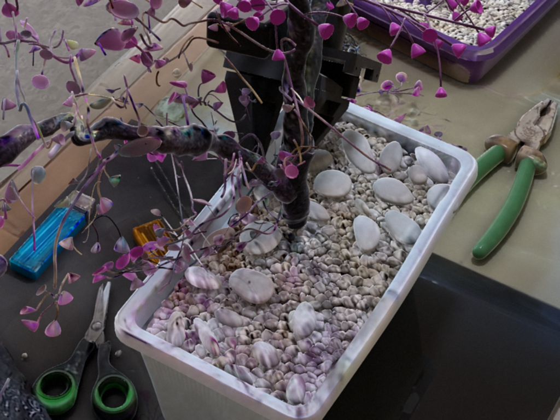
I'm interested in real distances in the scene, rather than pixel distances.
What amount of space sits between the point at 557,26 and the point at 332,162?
0.382 metres

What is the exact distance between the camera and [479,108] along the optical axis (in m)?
1.212

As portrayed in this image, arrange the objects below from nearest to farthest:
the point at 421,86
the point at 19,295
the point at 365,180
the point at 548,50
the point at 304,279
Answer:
the point at 304,279, the point at 365,180, the point at 19,295, the point at 421,86, the point at 548,50

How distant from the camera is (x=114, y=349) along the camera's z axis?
1.028 m

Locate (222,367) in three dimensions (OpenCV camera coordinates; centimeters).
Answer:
(-3.6, 9.7, 88.4)

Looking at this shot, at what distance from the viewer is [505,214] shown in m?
1.107

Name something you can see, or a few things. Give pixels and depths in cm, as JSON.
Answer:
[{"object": "green handled scissors", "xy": [61, 371], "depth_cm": 100.3}, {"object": "artificial purple flower tree", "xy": [306, 57], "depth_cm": 87.2}, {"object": "green handled pliers", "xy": [532, 164], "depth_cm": 114.5}, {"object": "white pebble", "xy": [392, 192], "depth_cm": 97.4}]

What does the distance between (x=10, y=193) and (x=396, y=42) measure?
55.2 cm

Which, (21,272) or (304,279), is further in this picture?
(21,272)

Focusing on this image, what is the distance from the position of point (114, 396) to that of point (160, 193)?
7.64 inches

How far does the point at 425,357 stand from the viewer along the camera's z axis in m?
1.034

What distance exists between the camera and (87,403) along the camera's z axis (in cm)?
99.6

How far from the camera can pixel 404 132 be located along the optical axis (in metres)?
1.007

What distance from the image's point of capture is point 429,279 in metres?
1.082

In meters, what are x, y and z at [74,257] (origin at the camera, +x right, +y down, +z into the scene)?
(-0.155, 0.036, 1.083)

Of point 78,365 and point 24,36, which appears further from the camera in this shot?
point 78,365

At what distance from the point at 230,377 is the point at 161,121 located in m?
0.370

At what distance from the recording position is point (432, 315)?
1059 millimetres
